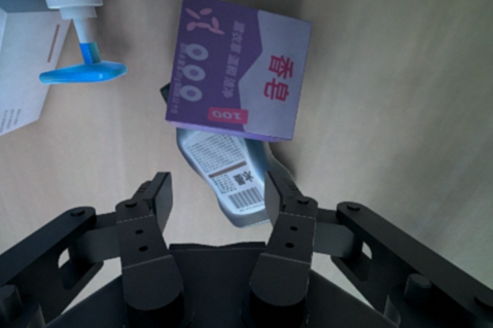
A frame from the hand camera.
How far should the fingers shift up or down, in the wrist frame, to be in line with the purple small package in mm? 74 millimetres up
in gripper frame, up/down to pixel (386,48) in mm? 77 millimetres up
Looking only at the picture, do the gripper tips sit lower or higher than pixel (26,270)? higher
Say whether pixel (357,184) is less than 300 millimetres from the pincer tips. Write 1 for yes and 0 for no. 1
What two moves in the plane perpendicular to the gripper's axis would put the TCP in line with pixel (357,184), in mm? 113 millimetres to the right / 24 millimetres down
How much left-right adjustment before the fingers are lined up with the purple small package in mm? 4 millimetres to the right
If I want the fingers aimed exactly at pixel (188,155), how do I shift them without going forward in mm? 23 millimetres to the left / 2 millimetres up
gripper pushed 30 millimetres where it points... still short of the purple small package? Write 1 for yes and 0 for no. 0
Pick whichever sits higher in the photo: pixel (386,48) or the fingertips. pixel (386,48)
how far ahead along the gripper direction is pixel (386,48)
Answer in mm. 39 millimetres
